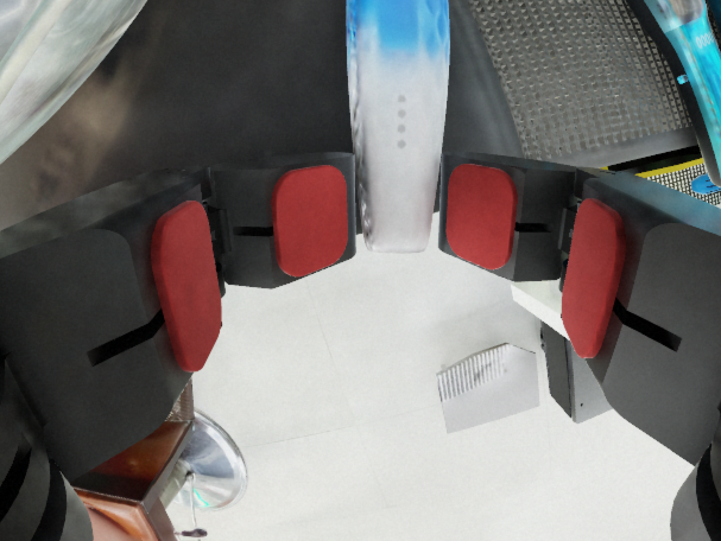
Q: Give the depth of the surface at [436, 93] relative to the camera. A rough figure will do.
A: 5 in.
Q: I'm trying to tell which is farther from the camera, the blue clipper near [700, 57] or the surface at [229, 386].
A: The surface at [229, 386].
Q: Give me the range from the camera to the surface at [437, 25]. A rough figure will do.
A: 5 in.
Q: Compute the norm of the vector from the surface at [437, 25] to the blue clipper near [700, 57]. A rough figure will do.
A: 6 in.
Q: i need the depth for the surface at [430, 500]
A rough figure will do.
A: 54 in.
Q: From the camera's point of view, which is nearer: the surface at [146, 210] or the surface at [618, 69]?
A: The surface at [146, 210].
